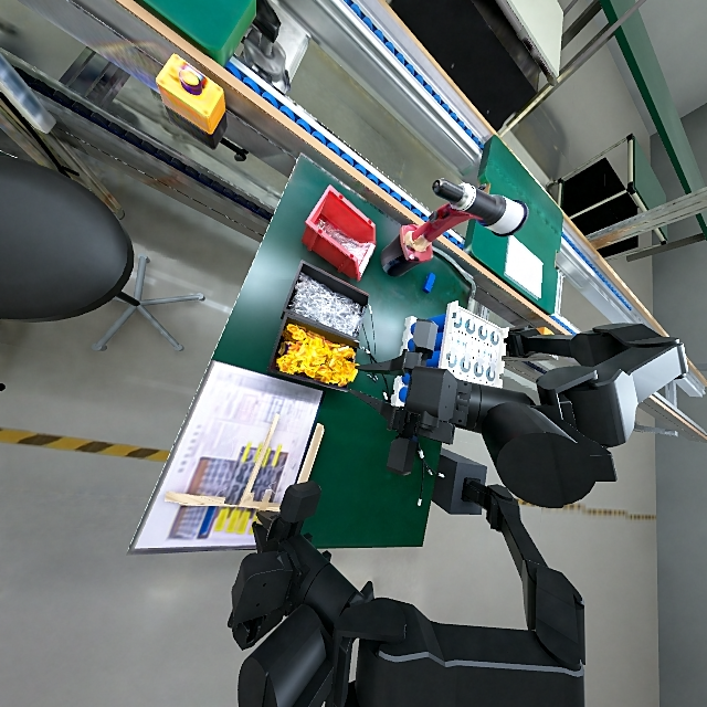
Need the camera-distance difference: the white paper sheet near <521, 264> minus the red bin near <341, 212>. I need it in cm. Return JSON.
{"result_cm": 28.6}
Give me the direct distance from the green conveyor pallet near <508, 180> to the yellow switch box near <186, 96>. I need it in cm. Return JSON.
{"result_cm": 94.1}
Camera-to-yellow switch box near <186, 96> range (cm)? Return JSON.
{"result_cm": 35.8}
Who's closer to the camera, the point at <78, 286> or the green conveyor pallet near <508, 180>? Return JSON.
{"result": "point at <78, 286>"}
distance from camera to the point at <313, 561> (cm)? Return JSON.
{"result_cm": 27.8}
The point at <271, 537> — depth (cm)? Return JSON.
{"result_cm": 30.9}
